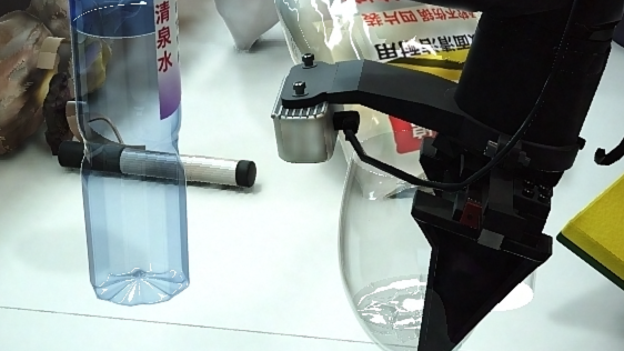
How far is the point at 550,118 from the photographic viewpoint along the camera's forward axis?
1.194 metres

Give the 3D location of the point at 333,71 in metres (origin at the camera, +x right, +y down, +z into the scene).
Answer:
(0.009, -0.046, 1.231)

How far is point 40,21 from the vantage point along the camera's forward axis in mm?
1948

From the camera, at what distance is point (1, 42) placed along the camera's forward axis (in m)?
1.901

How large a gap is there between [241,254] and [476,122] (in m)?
0.580

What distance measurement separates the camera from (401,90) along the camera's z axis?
1209 millimetres

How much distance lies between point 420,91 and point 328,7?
25.81 inches

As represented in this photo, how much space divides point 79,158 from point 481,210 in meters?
0.747

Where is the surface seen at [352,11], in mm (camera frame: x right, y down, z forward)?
(27, -108, 1856)

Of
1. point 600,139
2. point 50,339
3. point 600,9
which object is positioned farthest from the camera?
point 600,139

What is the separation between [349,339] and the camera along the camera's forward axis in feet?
5.392

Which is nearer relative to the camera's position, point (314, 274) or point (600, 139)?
point (314, 274)

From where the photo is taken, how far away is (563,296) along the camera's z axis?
1.689 metres

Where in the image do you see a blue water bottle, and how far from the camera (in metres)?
(118, 151), 1.651 metres

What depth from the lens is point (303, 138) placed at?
1.191 meters

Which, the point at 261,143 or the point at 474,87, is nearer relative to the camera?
the point at 474,87

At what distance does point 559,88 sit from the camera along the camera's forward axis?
1190mm

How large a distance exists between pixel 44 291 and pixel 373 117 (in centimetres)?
25.9
